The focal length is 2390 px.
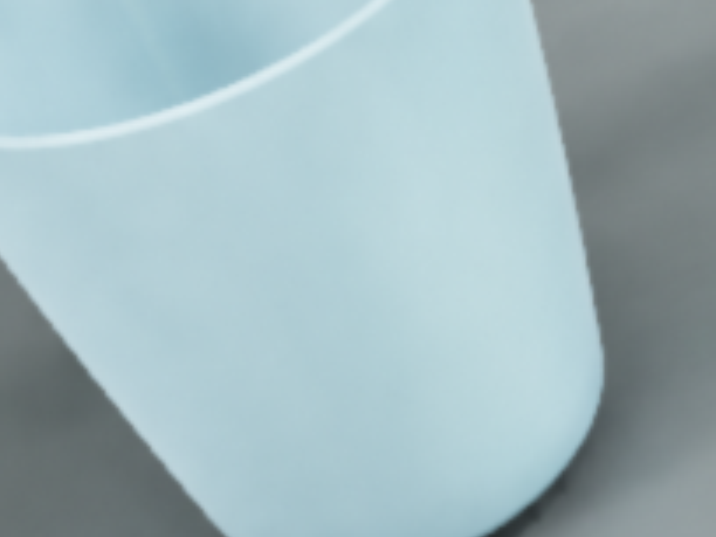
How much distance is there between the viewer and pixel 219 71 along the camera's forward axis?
32.3 centimetres

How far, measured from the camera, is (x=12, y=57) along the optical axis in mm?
304

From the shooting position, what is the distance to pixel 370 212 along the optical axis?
0.851 ft

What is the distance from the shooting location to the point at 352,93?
0.250m

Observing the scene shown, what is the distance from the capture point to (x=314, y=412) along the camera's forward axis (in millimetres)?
276

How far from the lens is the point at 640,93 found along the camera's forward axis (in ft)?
1.202

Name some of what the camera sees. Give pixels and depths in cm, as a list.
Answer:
- blue cup (307,96): 24.7 cm

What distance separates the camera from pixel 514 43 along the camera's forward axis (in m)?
0.270
